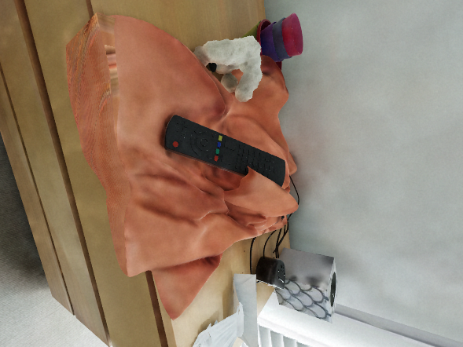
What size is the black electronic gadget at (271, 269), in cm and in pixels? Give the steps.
Physical span ≈ 6.3 cm
Edge pixels: (268, 285), (274, 257)
Apparent span = √((274 - 268)² + (285 - 257)²) = 29 px
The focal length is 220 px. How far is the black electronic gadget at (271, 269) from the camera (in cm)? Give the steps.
Depth = focal length × physical span / apparent span = 220 × 6.3 / 29 = 47.8 cm
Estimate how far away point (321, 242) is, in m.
0.655
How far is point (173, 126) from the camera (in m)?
0.292
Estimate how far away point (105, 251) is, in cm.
41.0
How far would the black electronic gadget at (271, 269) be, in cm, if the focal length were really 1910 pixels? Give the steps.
Depth = focal length × physical span / apparent span = 1910 × 6.3 / 29 = 414.9 cm
